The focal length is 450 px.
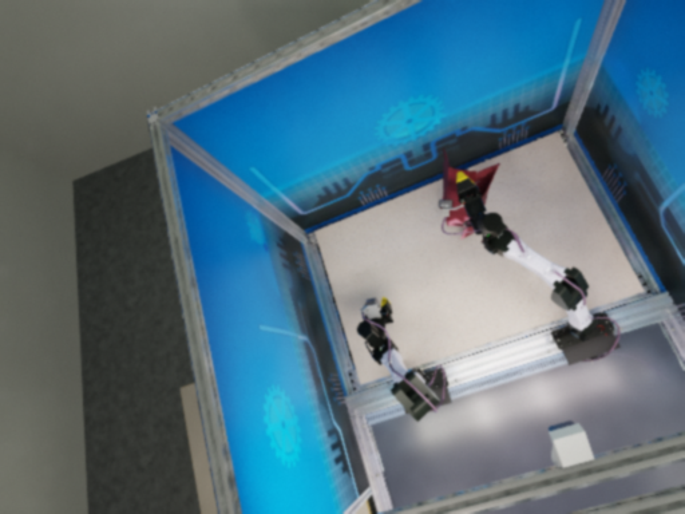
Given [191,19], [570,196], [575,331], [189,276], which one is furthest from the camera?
[191,19]

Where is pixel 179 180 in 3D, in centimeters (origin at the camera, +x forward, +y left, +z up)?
(117.2, 42.8, 20.2)

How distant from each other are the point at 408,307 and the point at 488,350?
1.141 ft

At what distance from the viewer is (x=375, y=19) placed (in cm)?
102.7

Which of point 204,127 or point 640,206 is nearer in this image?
point 204,127

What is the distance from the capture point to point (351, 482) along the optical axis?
60.52 inches

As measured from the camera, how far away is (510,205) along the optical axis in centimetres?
181.0

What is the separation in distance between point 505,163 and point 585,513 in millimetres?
1447

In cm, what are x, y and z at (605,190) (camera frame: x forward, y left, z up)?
(176.3, -104.1, 26.2)

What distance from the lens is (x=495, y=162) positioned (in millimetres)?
1871

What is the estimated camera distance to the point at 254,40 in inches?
108.52

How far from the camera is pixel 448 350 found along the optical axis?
1.742 metres

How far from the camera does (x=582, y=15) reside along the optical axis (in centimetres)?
126.6

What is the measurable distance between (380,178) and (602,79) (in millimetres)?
828

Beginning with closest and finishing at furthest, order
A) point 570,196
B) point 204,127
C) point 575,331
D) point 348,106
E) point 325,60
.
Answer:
point 325,60 < point 204,127 < point 348,106 < point 575,331 < point 570,196

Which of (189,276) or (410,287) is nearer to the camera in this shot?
(189,276)

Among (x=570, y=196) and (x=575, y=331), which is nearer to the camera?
(x=575, y=331)

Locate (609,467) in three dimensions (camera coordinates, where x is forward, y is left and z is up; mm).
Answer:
(708, -424, -335)

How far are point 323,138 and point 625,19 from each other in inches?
35.89

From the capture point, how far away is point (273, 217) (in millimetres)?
1757

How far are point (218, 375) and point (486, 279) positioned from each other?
1156 mm

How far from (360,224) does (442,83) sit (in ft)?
2.487

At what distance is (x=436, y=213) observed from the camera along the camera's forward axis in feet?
6.201
